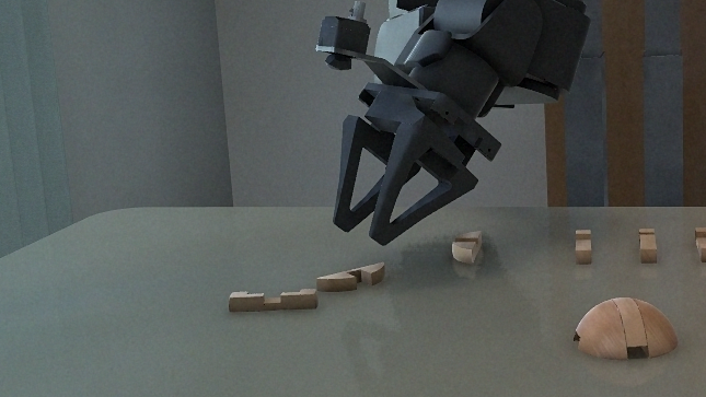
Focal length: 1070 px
farther item, pixel (571, 183) vs pixel (476, 102): Pixel (571, 183).
farther item, pixel (259, 287) vs pixel (602, 317): Pixel (259, 287).
pixel (467, 315) observed depth: 668 millimetres.
distance from camera to pixel (408, 220): 721 millimetres.
camera range to pixel (152, 360): 635 millimetres.
